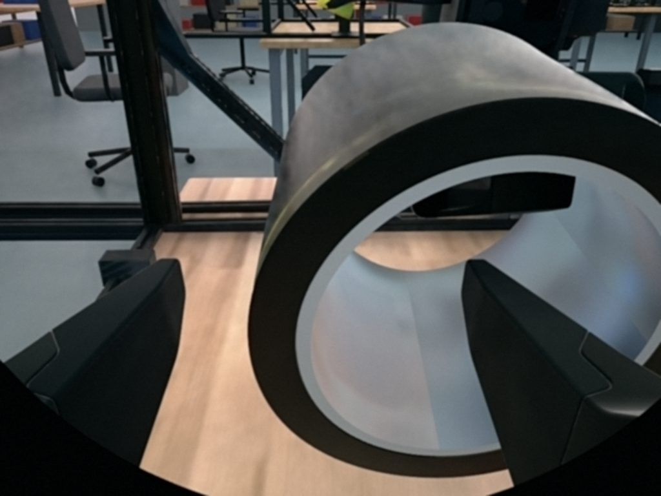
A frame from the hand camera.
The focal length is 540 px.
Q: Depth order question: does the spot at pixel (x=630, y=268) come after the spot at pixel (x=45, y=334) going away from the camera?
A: Yes
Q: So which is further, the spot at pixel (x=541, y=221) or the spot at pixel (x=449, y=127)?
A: spot at pixel (x=541, y=221)
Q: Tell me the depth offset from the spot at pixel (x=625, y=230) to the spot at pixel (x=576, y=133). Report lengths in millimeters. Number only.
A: -36
